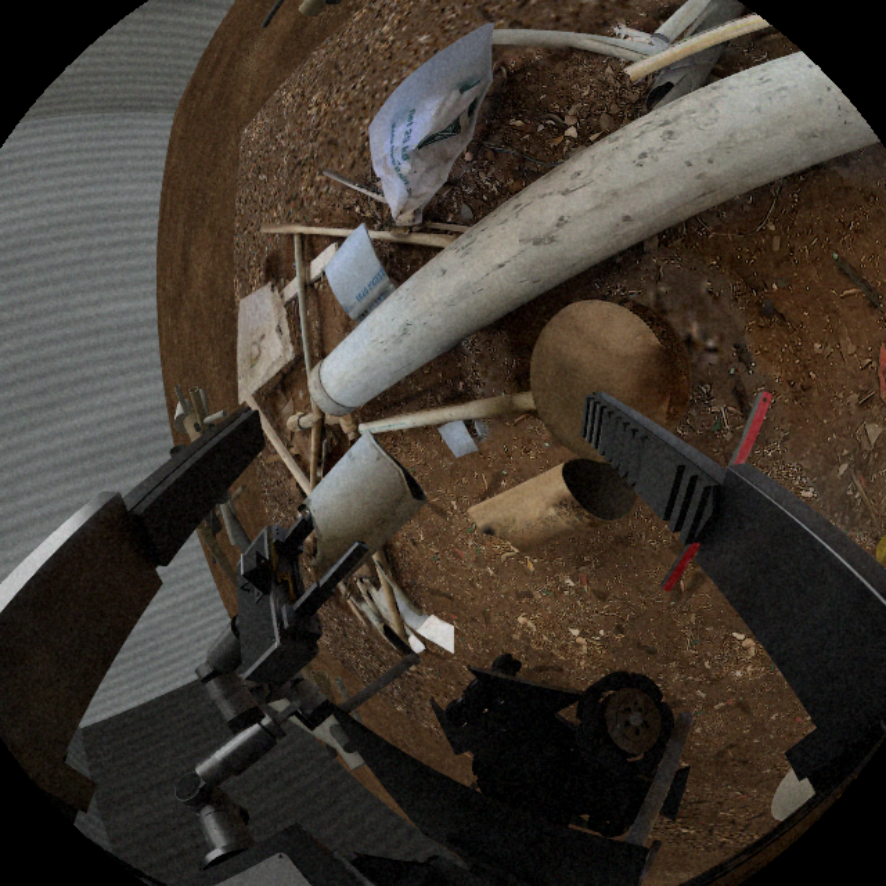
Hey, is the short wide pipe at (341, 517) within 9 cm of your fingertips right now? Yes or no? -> no
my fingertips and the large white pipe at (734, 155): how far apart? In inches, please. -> roughly 14.3 in
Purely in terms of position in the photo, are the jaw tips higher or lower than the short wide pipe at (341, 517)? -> higher
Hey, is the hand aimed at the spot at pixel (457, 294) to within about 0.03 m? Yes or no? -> no
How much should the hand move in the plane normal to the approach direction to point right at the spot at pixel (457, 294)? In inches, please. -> right by 1.6 in, up by 1.3 in
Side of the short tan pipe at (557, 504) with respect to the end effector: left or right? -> right
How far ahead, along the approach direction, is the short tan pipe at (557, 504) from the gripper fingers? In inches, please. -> roughly 9.6 in
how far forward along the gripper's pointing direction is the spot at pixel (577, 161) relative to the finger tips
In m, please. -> roughly 0.250 m
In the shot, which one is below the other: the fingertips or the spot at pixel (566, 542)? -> the spot at pixel (566, 542)
